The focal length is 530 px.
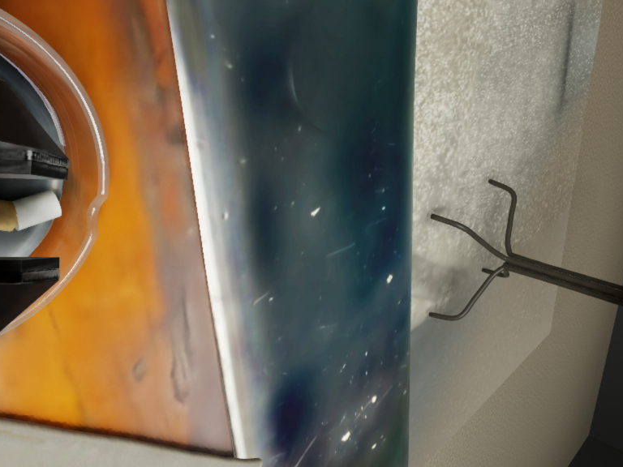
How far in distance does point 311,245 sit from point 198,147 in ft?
0.72

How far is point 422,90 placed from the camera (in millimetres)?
1621

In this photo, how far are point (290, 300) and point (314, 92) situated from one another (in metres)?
0.26

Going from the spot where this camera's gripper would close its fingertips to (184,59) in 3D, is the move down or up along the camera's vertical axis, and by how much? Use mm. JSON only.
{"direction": "up", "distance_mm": 160}

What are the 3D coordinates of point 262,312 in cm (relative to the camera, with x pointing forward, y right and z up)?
(64.5, -6.1, -9.8)

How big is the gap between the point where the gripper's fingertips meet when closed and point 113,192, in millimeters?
62

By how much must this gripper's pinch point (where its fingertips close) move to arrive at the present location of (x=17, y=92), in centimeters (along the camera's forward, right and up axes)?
(1.8, -1.2, 4.4)

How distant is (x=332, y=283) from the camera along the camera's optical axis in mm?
738

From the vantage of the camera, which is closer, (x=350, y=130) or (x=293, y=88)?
(x=293, y=88)

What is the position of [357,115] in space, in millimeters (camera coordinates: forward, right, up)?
(688, 60, 154)

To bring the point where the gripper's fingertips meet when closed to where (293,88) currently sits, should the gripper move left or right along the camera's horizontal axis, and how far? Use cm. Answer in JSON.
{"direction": "right", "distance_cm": 6.7}

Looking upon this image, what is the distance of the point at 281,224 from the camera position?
63.1cm

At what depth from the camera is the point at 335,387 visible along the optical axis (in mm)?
810

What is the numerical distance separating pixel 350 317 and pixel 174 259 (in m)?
0.57

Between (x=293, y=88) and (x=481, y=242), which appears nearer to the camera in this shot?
(x=293, y=88)

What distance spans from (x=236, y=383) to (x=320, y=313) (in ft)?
0.50

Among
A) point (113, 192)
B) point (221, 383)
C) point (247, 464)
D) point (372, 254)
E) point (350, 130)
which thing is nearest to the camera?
point (113, 192)

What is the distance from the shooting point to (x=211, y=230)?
0.56 m

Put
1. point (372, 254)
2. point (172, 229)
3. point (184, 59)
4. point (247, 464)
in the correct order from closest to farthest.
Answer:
point (172, 229) < point (247, 464) < point (184, 59) < point (372, 254)

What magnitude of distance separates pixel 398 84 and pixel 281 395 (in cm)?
45.9

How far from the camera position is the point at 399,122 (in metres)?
0.76

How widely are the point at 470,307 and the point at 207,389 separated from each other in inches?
70.66

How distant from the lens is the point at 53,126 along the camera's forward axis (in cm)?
18.4

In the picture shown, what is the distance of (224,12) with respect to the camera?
1.642ft

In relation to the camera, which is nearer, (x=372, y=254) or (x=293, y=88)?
(x=293, y=88)

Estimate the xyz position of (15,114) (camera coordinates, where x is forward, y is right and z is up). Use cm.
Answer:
(12.2, -7.0, 2.8)

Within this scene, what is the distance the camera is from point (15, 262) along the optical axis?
0.450ft
